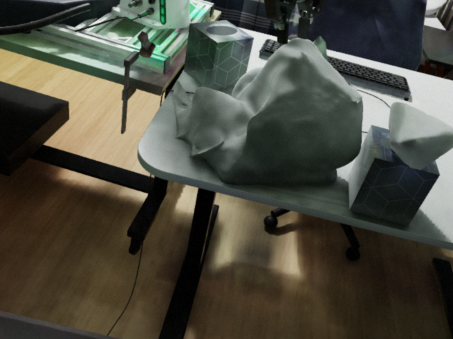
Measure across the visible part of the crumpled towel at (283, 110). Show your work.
Physical size ≈ 38.1 cm
Edges: (175, 115), (362, 108)
Size in the image = √((362 − 175)² + (115 − 108)²) = 187 px
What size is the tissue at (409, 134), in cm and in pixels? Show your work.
Physical size ≈ 11.3 cm
Edges: (388, 122), (443, 154)
Size in the image = √((443 − 388)² + (154 − 122)²) = 64 px
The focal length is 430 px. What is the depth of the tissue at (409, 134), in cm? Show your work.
Depth = focal length × physical size ÷ size in the image = 430 × 11.3 ÷ 64 = 75.9 cm
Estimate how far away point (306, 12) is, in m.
0.790
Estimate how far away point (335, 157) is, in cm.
80.2
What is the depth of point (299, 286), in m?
1.524
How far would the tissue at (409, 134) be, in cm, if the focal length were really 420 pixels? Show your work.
Depth = focal length × physical size ÷ size in the image = 420 × 11.3 ÷ 64 = 74.2 cm
